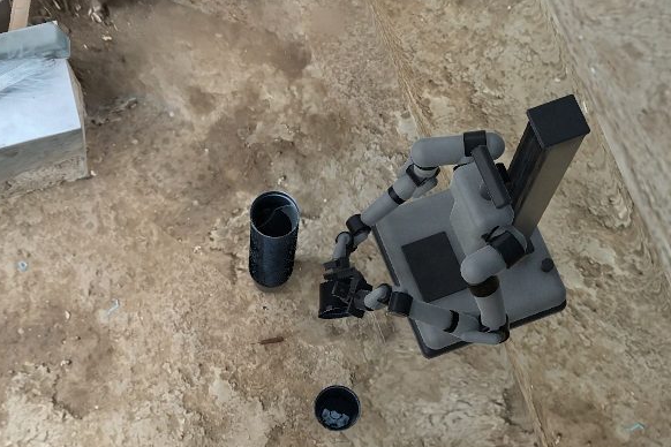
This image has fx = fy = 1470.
From the image, the width of the black plastic pot located at 336,402 is estimated at 0.15 m.
The pale grey block located at 51,45 lies at a distance from the grey block located at 36,119 of about 0.25 m.
